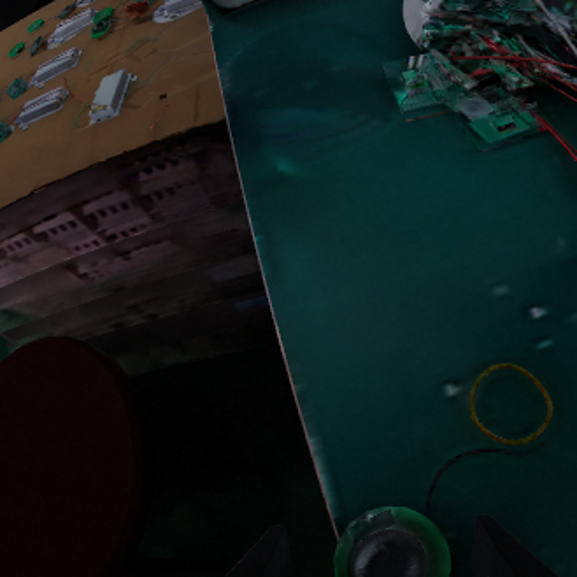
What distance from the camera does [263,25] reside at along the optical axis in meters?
0.21

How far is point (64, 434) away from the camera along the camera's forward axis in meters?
0.47

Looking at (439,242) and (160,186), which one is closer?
(439,242)

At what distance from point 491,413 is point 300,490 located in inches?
30.65

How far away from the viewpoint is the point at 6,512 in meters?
0.46

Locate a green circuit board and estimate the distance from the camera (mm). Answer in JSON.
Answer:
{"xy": [491, 128], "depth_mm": 151}

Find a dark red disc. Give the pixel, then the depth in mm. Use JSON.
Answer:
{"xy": [41, 463], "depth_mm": 468}

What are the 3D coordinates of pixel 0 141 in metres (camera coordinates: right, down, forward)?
(-0.330, -0.177, 0.492)

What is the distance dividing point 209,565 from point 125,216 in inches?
22.63

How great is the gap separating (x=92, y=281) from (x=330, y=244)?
54.9 centimetres

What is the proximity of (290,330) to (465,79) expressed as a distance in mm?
103

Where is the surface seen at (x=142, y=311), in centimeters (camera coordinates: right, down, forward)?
(-21.3, 2.8, 70.8)

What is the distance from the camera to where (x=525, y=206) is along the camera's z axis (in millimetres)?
138

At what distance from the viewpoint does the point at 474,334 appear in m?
0.12

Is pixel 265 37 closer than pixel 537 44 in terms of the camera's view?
No

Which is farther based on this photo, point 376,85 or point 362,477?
point 376,85

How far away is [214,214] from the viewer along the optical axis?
21.61 inches

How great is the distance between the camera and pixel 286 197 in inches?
6.34

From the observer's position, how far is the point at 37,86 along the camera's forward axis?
0.52 meters
